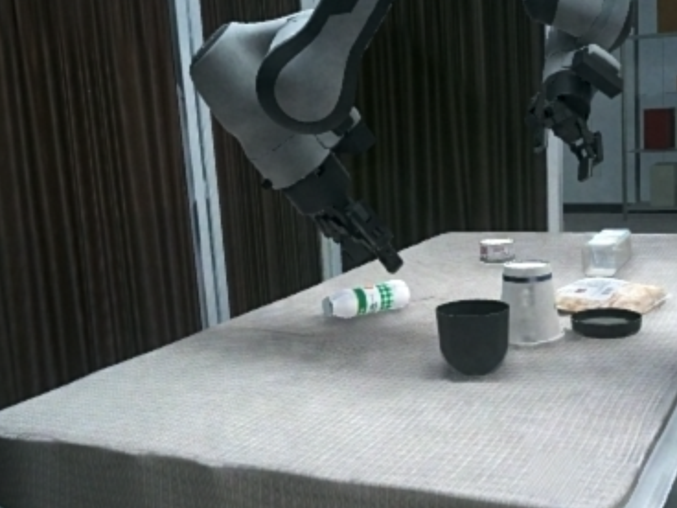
From where this photo was taken, how far away is the black round container at [484, 352] (millimetres)?
872
Please estimate how far the black round tray at [631, 319] lies from the black round container at [484, 352]. (in millimetres)
256
Say the depth of point [326, 13]. (in millimetres)
874
For this image, is point [466, 378] less than 500 mm away from the camera? True or false?
False.
Is point [179, 348] at a shallower depth than point [620, 41]? True or false?
True.
What is the distance between the camera and the black round tray at [631, 319] (millimetres)?
1028
In three-dimensional space, how far apart are point [554, 269] and point [620, 41] (millimetres)?
386
Which is nearer in depth, point [554, 269] or point [527, 302]?
point [527, 302]
